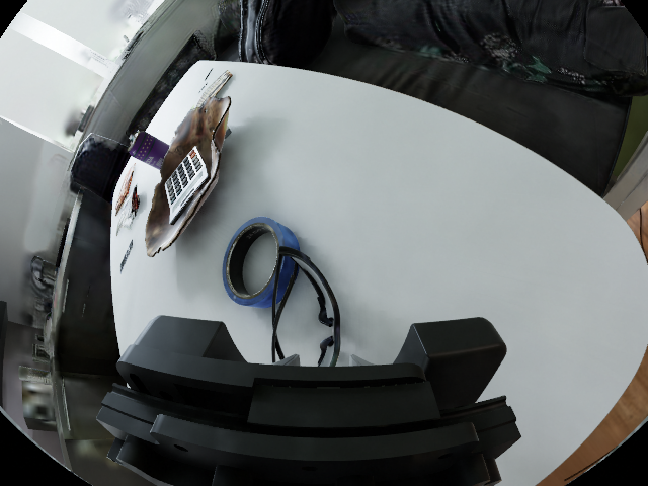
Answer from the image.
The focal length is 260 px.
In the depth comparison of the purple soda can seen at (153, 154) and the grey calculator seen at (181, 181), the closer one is the grey calculator.
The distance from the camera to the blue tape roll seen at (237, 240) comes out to 0.286 m.
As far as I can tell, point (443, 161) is 0.208 m from the camera.
